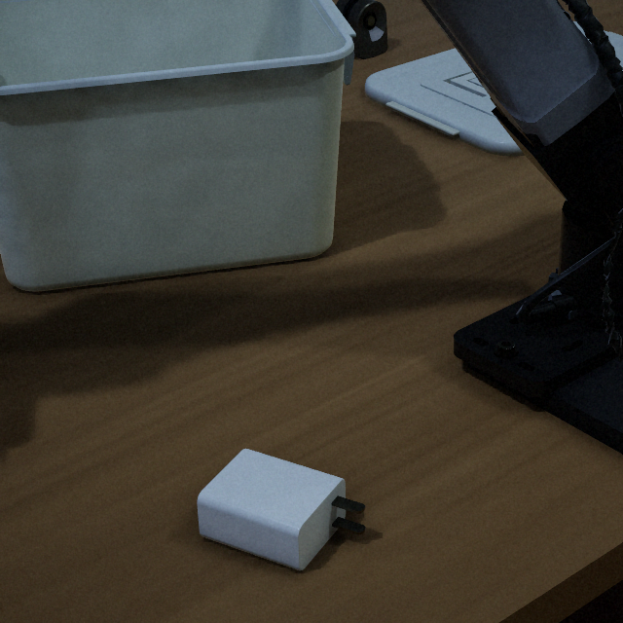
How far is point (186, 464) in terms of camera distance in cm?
74.8

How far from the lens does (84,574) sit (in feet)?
2.213

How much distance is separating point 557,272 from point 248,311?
0.190m

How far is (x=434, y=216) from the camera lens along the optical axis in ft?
3.250

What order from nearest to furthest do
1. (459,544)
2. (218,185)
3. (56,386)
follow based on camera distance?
(459,544) < (56,386) < (218,185)

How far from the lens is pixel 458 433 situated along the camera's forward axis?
2.512 ft

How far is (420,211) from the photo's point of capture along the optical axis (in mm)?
998

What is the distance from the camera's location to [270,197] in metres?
0.905

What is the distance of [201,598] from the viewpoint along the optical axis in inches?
25.91

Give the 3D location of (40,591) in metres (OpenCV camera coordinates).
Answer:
(-0.126, 0.130, 0.665)

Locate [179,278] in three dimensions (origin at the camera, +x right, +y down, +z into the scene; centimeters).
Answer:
(-8.5, -2.1, 92.3)

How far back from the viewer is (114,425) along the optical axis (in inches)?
30.73

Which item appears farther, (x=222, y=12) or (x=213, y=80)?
(x=222, y=12)

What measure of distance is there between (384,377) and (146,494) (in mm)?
164

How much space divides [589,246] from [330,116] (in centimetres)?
18.9

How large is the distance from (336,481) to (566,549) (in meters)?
0.114

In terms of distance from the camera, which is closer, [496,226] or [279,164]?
[279,164]
